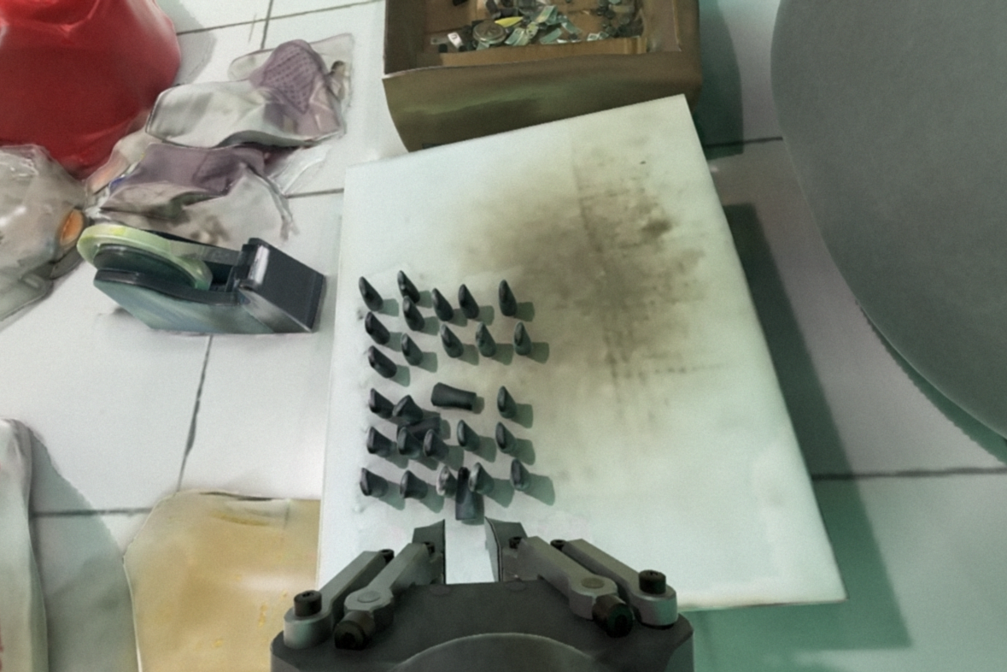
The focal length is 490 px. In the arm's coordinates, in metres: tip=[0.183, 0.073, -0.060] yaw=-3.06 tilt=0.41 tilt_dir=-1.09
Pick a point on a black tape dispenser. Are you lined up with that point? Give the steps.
Black tape dispenser: pixel (150, 284)
Where the gripper would land: (472, 527)
Error right in the picture ≈ -0.259 m
Error up in the picture ≈ 0.206 m
Picture right, in the arm's axes = (cos(yaw), sin(yaw)) = (cos(-3.06), sin(-3.06)) = (-0.997, -0.082)
Picture up, in the arm's axes = (-sin(yaw), cos(yaw)) = (0.082, -0.997)
Move = error right × picture right + error up × picture up = -0.259 × (-0.997, -0.082) + 0.206 × (0.082, -0.997) = (0.275, -0.184) m
Goal = tip + move = (0.183, 0.073) + (0.275, -0.184) = (0.458, -0.111) m
Distance to move = √(0.275² + (-0.184)²) = 0.331 m
Lined up (within 0.02 m)? 0.331 ≥ 0.02, so no
